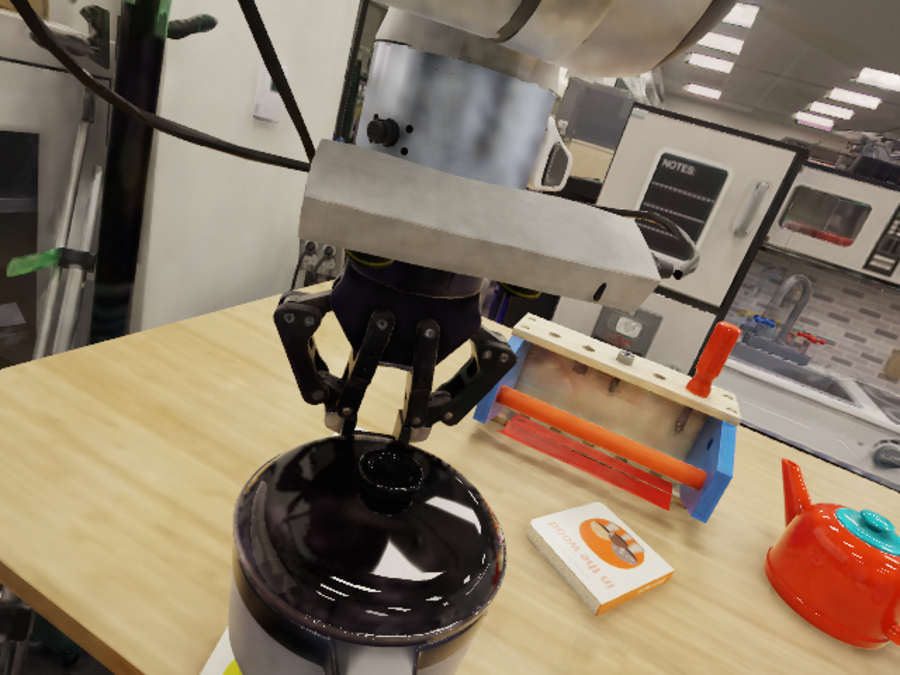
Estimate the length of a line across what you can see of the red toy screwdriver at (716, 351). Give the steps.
Physical size ~ 8.1 cm
Endpoints: (695, 394), (731, 324)
Size in pixels = sqrt((731 - 695)**2 + (394 - 324)**2) = 79 px
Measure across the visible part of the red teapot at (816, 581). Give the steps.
Physical size ~ 8.6 cm
Endpoints: (793, 610), (854, 535)
Size in pixels = sqrt((854 - 793)**2 + (610 - 535)**2) = 97 px
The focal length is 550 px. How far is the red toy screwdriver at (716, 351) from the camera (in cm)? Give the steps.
Depth = focal length * physical size / size in pixels = 550 * 8.1 / 79 = 56.4 cm
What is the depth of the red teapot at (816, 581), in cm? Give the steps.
Depth = focal length * physical size / size in pixels = 550 * 8.6 / 97 = 48.8 cm
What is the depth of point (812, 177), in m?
1.021
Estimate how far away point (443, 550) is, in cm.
23.4
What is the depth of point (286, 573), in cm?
20.8
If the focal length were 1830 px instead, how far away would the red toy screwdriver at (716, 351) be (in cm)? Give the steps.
Depth = focal length * physical size / size in pixels = 1830 * 8.1 / 79 = 187.6 cm
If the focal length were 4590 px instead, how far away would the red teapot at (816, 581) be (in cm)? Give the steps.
Depth = focal length * physical size / size in pixels = 4590 * 8.6 / 97 = 406.9 cm
